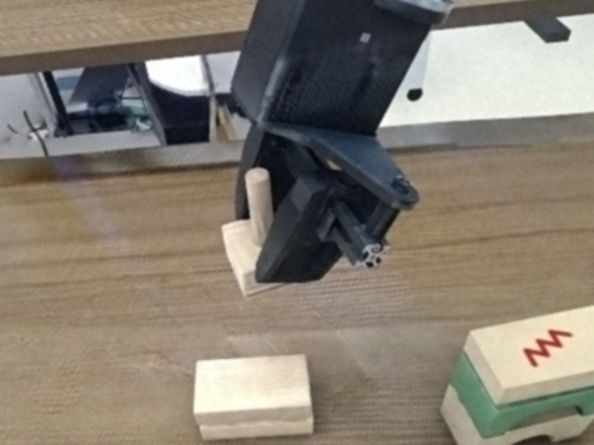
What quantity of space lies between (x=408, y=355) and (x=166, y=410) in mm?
147

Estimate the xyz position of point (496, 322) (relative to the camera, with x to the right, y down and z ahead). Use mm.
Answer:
(122, 62, 332)

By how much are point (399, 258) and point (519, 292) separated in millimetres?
77

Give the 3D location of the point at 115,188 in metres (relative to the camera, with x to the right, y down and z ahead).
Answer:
(-0.162, -0.030, 0.434)

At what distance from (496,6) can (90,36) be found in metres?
0.29

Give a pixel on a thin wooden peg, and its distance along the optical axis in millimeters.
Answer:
(257,205), 190 millimeters

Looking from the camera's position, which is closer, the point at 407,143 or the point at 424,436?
the point at 424,436

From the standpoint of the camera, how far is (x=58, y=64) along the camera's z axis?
349 millimetres

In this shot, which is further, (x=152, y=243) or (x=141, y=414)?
(x=152, y=243)

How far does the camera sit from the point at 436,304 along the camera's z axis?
0.34 metres

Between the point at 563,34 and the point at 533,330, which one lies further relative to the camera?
the point at 563,34

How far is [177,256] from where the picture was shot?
1.228 ft

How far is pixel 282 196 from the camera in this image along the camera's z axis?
215mm

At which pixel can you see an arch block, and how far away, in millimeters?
(463, 426), 263 millimeters

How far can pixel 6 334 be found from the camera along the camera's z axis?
0.32m

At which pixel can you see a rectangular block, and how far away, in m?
(219,392), 0.263 m

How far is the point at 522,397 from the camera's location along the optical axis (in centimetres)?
22.8

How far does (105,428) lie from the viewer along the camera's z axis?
27.8 centimetres

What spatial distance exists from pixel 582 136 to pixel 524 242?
0.16 m

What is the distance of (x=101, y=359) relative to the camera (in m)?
0.31
